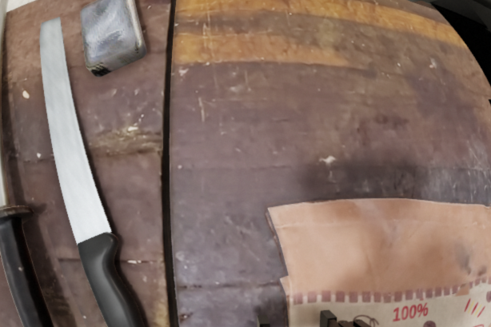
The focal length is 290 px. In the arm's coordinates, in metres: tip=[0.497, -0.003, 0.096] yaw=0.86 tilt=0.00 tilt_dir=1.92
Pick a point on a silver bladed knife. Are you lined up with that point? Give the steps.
Silver bladed knife: pixel (69, 161)
Where the gripper would land: (289, 317)
Offset right in the image: about -0.173 m
Offset up in the image: about 0.126 m
Image right, in the arm's axes = (cos(yaw), sin(yaw)) = (cos(0.86), sin(0.86)) = (0.652, 0.758)
Image up, in the arm's axes = (-sin(yaw), cos(yaw)) = (-0.758, 0.652)
Move = offset right * image right + offset up * image up = -0.173 * (0.652, 0.758) + 0.126 * (-0.758, 0.652) = (-0.208, -0.049) m
Goal = tip + move = (0.497, -0.003) + (-0.208, -0.049) = (0.289, -0.052) m
Distance to move = sqrt((-0.208)^2 + (-0.049)^2) = 0.214 m
Lined up (within 0.02 m)? 0.214 >= 0.02, so no
